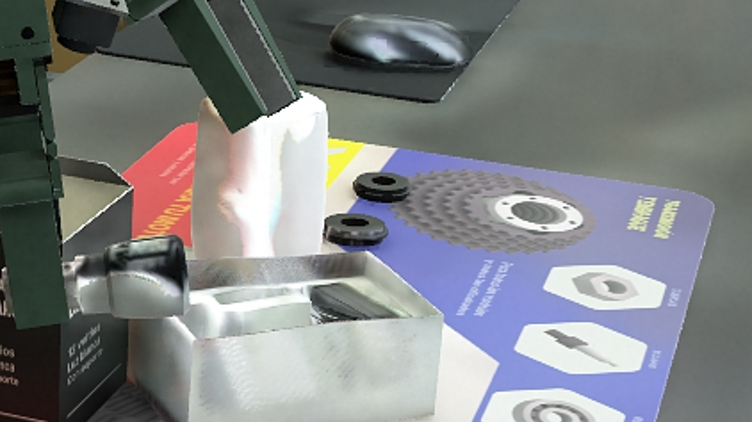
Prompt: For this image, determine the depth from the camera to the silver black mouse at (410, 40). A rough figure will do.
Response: roughly 1.7 metres

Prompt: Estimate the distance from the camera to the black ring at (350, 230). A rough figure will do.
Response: roughly 1.3 metres

